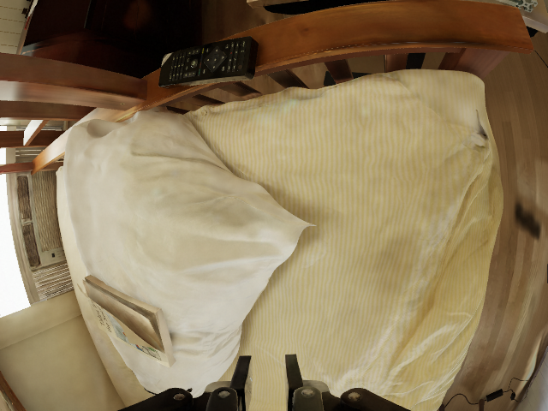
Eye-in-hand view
quick check: the white pillow at (146,172) or the black remote at (210,56) closer to cam?
the black remote

What depth would a depth sensor at the camera report for the point at (132,327) in millimetres?
about 343 mm

Report the depth value at the point at (135,143). Report lengths in millimetres.
about 329 mm

The book at (147,336) from the point at (491,102), distance in millimetres?
about 1459 mm

Which is closest to the camera between the book at (147,336) and the point at (491,102)?
the book at (147,336)

Looking at this photo, what's the depth of the point at (291,2) in millimetres?
about 383 mm

